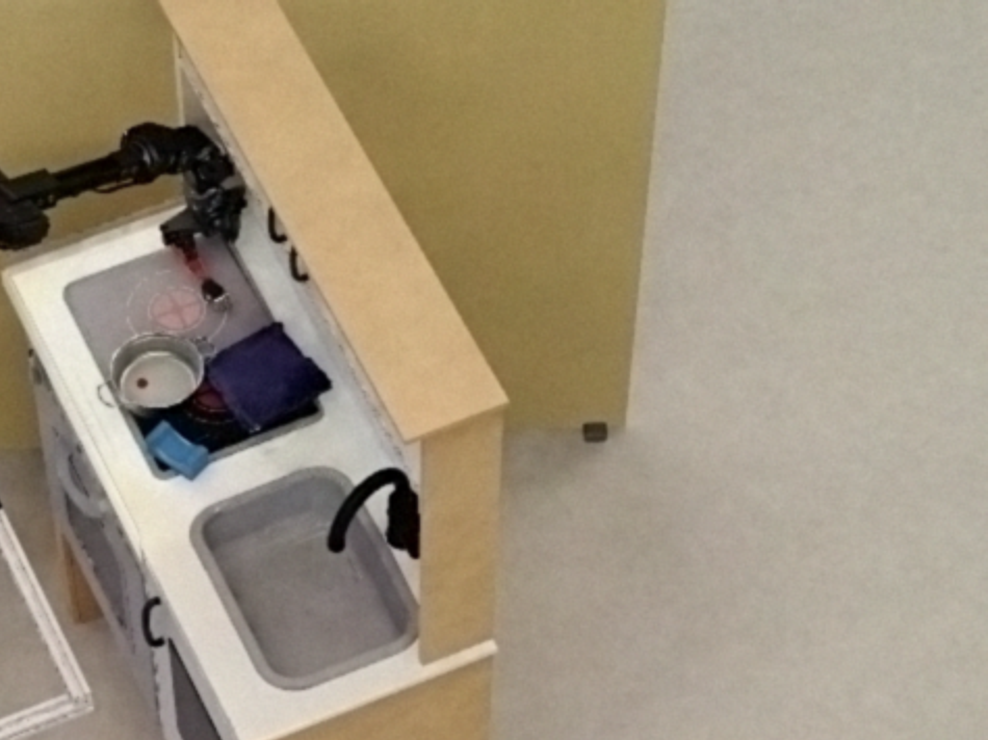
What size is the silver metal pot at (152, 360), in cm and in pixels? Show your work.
Actual size ≈ 10.1 cm
Edges: (114, 352), (199, 391)
Apparent size = √((199 − 114)² + (391 − 352)²) = 94 px
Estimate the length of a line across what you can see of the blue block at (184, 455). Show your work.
Actual size ≈ 6.9 cm
Edges: (150, 433), (205, 469)
Apparent size = √((205 − 150)² + (469 − 433)²) = 66 px
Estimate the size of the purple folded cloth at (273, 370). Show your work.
Actual size ≈ 10.4 cm
Edges: (222, 401), (303, 353)
Apparent size = √((303 − 222)² + (401 − 353)²) = 94 px
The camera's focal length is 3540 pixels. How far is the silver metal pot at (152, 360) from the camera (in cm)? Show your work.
Distance = focal length × actual size / apparent size = 3540 × 10.1 / 94 = 380.4 cm
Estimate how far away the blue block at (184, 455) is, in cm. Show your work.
Distance = focal length × actual size / apparent size = 3540 × 6.9 / 66 = 370.1 cm
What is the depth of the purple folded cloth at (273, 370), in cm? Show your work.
Distance = focal length × actual size / apparent size = 3540 × 10.4 / 94 = 391.7 cm
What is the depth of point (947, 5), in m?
4.916
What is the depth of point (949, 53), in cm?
487.1
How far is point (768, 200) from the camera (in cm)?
474.4
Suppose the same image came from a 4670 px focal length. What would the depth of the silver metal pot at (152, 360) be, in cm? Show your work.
Distance = focal length × actual size / apparent size = 4670 × 10.1 / 94 = 501.8 cm
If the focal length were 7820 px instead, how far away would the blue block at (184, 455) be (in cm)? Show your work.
Distance = focal length × actual size / apparent size = 7820 × 6.9 / 66 = 817.5 cm
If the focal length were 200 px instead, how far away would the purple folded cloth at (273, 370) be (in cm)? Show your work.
Distance = focal length × actual size / apparent size = 200 × 10.4 / 94 = 22.1 cm
